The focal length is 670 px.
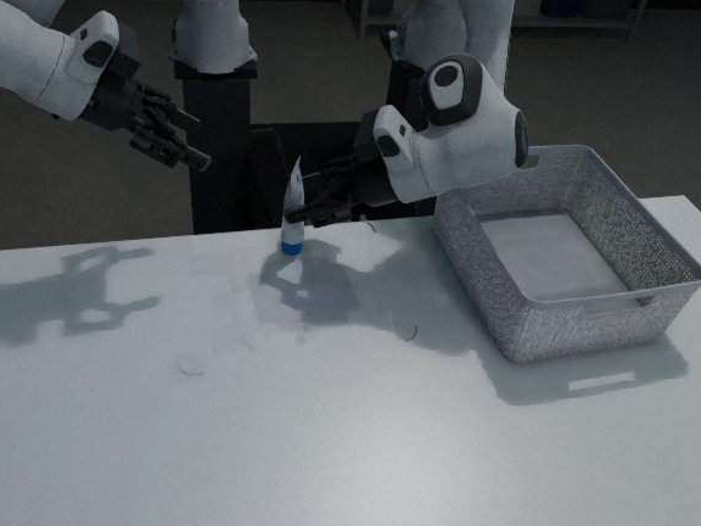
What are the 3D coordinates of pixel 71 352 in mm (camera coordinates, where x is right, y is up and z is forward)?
(-352, -113, 850)

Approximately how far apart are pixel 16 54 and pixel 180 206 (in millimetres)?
1610

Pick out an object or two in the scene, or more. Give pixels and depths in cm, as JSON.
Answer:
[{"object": "gray basket", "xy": [555, 270], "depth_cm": 105.7}]

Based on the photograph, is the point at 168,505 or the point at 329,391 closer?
the point at 168,505

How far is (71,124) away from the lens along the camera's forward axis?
2.63m

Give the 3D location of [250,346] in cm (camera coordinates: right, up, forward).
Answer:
(-13.2, -11.0, 88.5)

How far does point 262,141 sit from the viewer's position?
1.60 m

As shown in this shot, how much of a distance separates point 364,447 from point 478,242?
0.33 meters

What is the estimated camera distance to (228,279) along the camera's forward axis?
97.6cm

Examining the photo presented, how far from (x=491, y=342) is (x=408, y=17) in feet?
2.97

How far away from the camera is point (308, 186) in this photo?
1.01 m

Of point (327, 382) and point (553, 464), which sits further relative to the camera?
point (327, 382)

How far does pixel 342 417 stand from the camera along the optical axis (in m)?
0.81

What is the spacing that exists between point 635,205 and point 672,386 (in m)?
0.28

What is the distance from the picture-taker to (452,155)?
84.5 centimetres

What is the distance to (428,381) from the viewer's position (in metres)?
0.87

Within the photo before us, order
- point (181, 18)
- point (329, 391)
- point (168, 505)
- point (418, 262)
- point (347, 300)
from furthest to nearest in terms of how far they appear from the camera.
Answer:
point (181, 18), point (418, 262), point (347, 300), point (329, 391), point (168, 505)

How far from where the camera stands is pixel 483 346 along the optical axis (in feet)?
3.04
